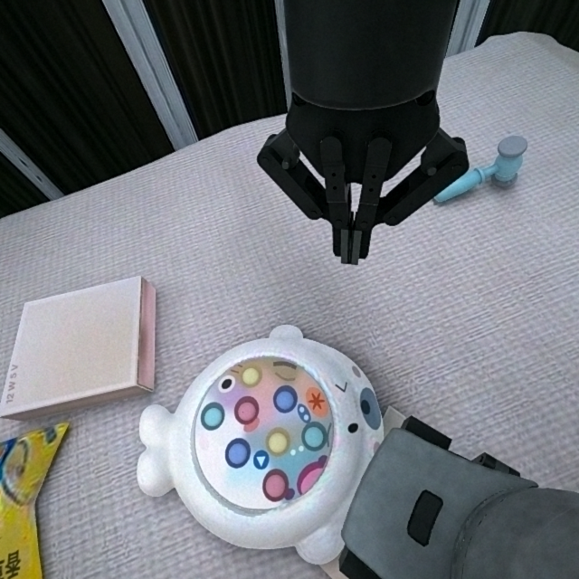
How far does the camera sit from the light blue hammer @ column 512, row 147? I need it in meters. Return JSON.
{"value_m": 0.434}
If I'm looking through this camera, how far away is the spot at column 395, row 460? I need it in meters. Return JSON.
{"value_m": 0.168}
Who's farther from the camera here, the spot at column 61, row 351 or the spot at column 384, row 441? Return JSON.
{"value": "spot at column 61, row 351"}
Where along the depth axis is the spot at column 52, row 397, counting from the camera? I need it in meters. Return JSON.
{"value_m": 0.381}
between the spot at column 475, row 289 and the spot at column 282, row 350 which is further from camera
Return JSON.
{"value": "spot at column 475, row 289"}
